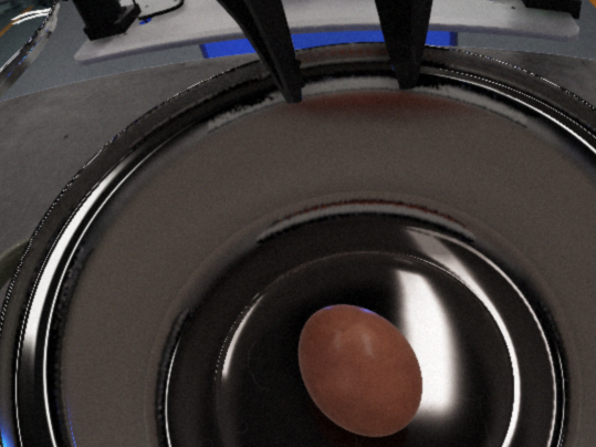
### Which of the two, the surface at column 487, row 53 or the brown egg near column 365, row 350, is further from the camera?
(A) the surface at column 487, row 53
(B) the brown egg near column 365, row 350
A

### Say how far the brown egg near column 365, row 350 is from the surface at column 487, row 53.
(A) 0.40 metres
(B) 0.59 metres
A

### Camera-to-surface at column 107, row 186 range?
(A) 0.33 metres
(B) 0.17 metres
B

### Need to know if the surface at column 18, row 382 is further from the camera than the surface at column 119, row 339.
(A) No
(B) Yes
A

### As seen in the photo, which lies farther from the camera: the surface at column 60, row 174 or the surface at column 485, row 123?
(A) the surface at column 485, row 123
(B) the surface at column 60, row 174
B

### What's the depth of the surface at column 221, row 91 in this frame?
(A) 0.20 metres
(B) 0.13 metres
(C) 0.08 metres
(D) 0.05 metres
A

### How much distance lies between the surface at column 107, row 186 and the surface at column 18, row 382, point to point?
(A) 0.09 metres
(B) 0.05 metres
A

